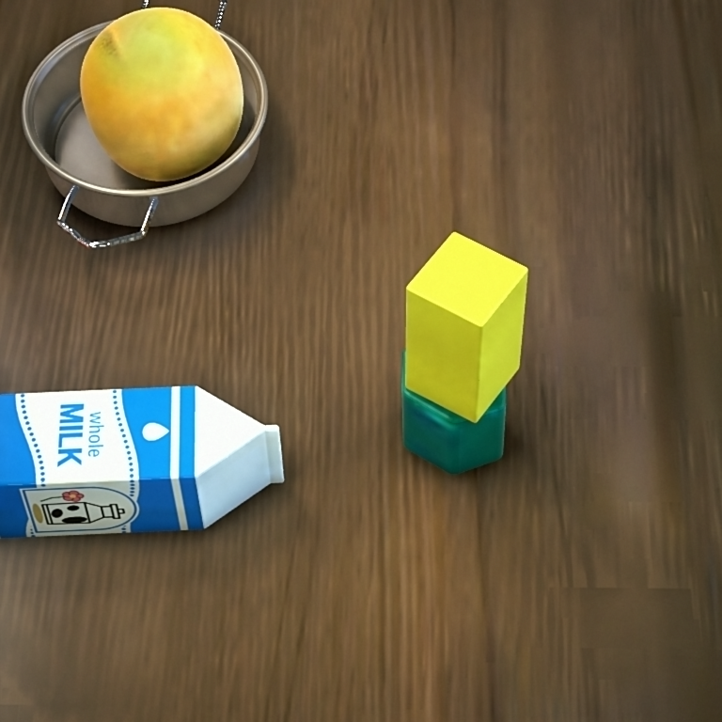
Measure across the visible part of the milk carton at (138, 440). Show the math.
True size ≈ 5.4 cm
Edges: (136, 388), (143, 531)
Apparent size = sqrt((143 - 136)^2 + (531 - 388)^2) = 143 px
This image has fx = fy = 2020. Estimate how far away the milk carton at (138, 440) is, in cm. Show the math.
Distance from the camera = focal length * true size / apparent size = 2020 * 5.4 / 143 = 76.3 cm
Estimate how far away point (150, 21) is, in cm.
79.6
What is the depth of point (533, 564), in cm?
73.6
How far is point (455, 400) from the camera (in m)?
0.717
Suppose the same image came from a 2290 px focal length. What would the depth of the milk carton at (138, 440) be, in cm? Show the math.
Distance from the camera = focal length * true size / apparent size = 2290 * 5.4 / 143 = 86.5 cm
